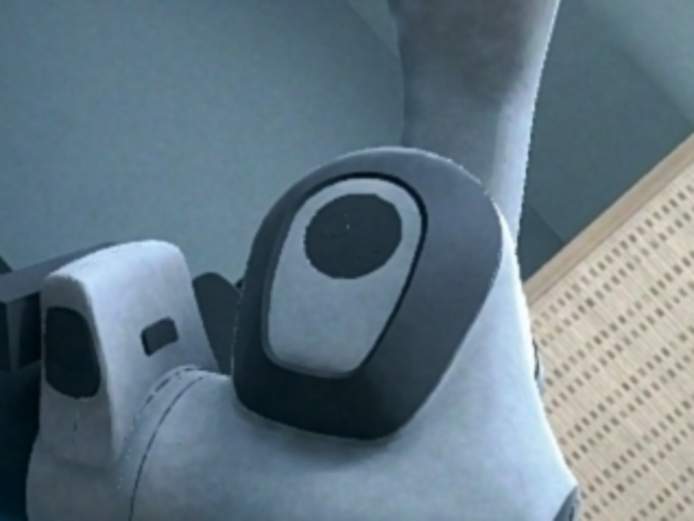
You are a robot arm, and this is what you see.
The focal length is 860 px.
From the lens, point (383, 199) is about 29.0 centimetres away.
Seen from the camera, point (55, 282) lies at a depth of 28.2 centimetres.
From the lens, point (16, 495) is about 30.2 centimetres away.
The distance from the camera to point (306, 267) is 28.3 centimetres.
